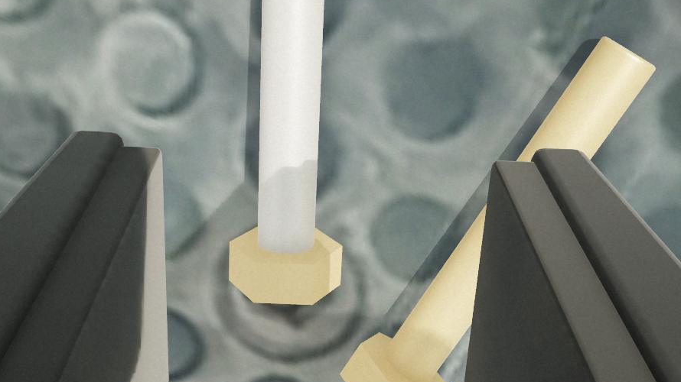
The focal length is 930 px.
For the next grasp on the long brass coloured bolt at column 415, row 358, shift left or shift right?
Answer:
To bring the tool in line with the long brass coloured bolt at column 415, row 358, nudge it right.
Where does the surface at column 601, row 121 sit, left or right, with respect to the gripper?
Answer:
The surface at column 601, row 121 is positioned to the gripper's right.
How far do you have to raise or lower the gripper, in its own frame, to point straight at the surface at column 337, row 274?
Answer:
The gripper's vertical error to the surface at column 337, row 274, expressed in its own frame, is 27 millimetres down.
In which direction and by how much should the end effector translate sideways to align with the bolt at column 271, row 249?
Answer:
The lateral move that lines the hand up with the bolt at column 271, row 249 is 7 millimetres left.
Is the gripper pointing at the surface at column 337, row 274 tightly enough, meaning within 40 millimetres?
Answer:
Yes
